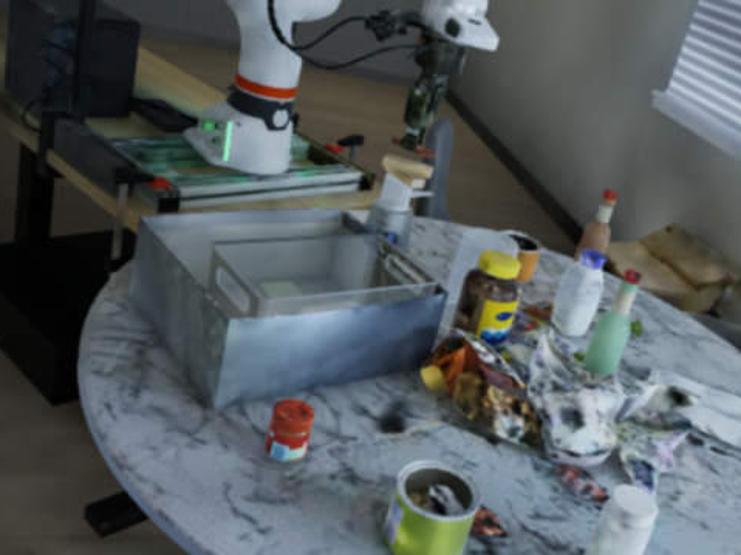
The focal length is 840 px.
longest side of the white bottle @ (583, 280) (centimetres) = 11.6
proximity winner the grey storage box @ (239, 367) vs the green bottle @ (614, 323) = grey storage box
